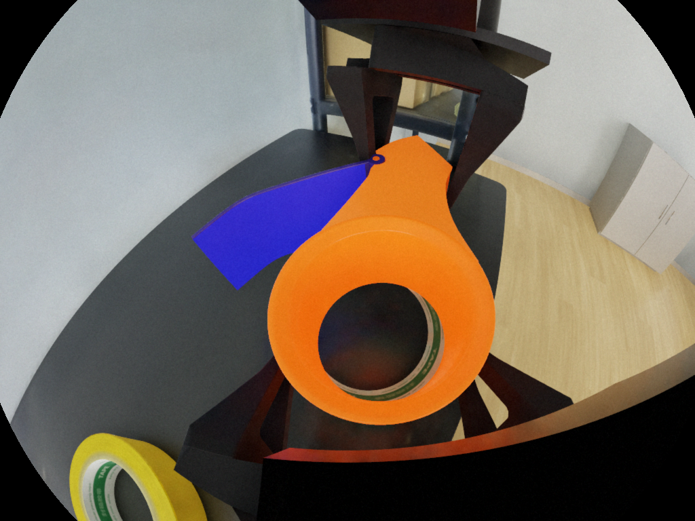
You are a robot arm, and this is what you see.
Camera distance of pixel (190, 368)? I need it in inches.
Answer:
6.7 in
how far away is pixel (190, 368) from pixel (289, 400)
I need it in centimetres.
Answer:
11.4 cm
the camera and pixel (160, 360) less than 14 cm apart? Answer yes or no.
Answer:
no
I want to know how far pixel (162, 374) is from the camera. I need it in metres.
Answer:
0.163 m
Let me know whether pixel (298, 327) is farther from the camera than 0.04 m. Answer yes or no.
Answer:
yes
